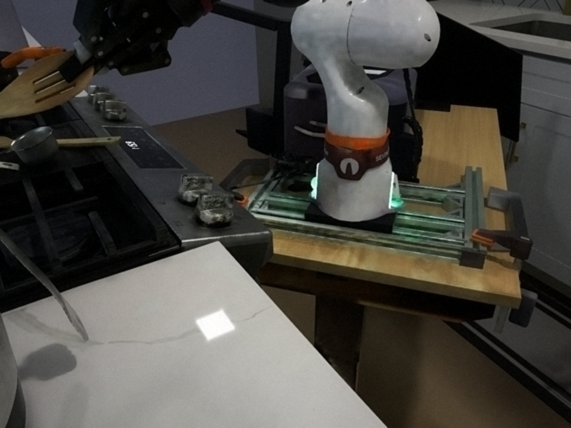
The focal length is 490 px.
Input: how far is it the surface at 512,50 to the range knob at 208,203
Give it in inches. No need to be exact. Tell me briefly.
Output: ~51 inches
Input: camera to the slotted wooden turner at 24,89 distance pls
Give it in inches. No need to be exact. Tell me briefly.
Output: About 19 inches from the camera.
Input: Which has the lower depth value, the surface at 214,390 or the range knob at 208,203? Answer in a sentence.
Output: The surface at 214,390 is in front.
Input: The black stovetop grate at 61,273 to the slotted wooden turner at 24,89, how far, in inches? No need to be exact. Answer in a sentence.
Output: It comes to 8 inches.
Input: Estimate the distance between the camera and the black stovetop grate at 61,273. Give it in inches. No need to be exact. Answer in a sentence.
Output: The camera is 21 inches from the black stovetop grate at 61,273.
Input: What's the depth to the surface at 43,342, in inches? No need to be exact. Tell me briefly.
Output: Approximately 19 inches.
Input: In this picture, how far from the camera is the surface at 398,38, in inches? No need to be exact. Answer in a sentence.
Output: I'd say 29 inches.
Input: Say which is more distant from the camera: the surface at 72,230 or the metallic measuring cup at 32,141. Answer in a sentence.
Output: The metallic measuring cup at 32,141 is the farther one.
